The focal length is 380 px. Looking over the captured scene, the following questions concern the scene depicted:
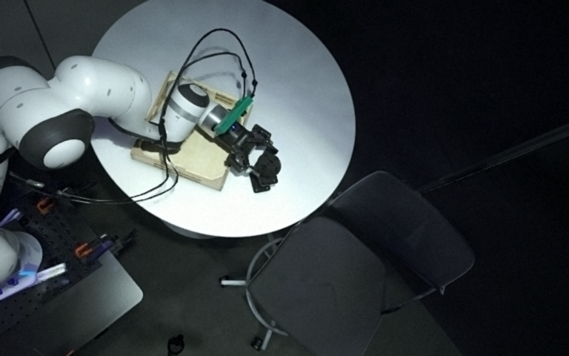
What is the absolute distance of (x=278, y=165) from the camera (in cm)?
109.2

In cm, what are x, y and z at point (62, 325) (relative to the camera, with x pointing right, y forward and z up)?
(-62.4, 106.4, -41.4)

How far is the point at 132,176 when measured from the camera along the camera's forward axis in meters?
1.11

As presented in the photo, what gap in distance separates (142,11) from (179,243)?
1260 millimetres

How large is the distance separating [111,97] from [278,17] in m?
0.93

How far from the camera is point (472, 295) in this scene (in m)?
2.03

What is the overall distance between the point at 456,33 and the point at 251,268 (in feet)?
4.51

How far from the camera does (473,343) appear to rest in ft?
7.50

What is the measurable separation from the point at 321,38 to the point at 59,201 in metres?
1.41

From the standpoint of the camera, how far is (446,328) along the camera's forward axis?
2414mm

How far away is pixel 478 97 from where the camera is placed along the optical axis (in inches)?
54.77

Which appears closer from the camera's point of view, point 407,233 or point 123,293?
point 123,293

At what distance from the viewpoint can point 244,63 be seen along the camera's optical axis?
1.33 metres

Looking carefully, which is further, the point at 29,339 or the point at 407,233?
the point at 407,233

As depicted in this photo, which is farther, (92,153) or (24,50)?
(92,153)

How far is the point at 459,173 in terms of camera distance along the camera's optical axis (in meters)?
1.62

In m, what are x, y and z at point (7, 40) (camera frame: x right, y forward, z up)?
(-1.095, 1.492, 0.543)

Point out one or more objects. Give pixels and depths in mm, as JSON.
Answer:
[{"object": "black tapered disc", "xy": [264, 162], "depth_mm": 1080}, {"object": "black angular support", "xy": [257, 185], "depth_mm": 1209}, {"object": "chair", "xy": [348, 282], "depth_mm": 1513}]
